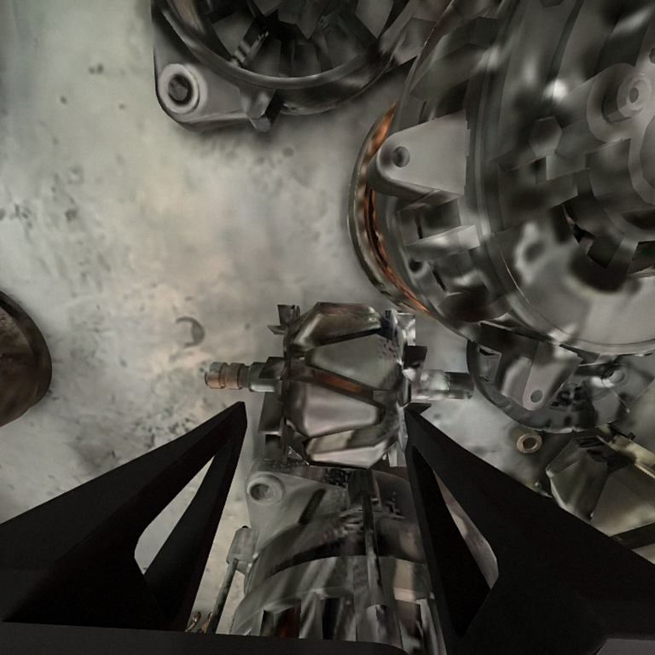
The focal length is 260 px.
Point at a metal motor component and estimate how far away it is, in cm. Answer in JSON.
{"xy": [324, 386], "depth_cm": 10.1}
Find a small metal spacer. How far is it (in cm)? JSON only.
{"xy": [521, 438], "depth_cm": 18.6}
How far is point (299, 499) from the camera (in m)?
0.140
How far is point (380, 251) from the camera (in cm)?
12.4
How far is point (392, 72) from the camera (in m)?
0.138
